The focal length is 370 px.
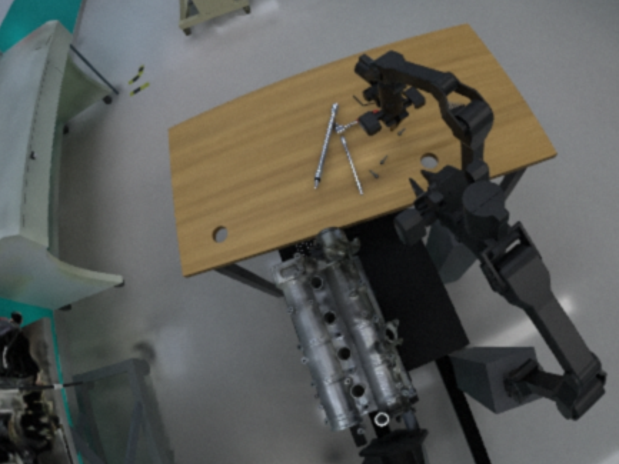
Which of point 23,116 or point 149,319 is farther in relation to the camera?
point 149,319

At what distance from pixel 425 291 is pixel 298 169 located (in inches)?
20.62

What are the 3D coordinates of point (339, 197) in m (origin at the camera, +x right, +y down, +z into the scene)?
(0.085, -0.097, 1.029)

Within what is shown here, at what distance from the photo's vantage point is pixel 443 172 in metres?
0.50

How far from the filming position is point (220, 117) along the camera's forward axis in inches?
48.31

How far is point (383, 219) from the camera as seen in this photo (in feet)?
3.65

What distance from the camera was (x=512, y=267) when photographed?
43.0cm

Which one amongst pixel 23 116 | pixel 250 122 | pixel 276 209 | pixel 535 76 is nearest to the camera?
pixel 276 209

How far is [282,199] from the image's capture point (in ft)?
3.51

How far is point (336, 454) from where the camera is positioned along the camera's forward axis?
1.48 m

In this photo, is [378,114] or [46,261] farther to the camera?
[46,261]

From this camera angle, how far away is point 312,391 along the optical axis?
159.6cm

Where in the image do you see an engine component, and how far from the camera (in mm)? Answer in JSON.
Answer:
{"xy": [333, 296], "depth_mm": 771}

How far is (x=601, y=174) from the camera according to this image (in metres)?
1.54

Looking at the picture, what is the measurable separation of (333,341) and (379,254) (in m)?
0.41

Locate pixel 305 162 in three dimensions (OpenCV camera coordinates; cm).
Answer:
(-1.3, -21.2, 109.0)

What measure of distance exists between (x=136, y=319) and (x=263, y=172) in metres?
1.37

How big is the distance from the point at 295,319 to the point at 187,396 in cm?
133.6
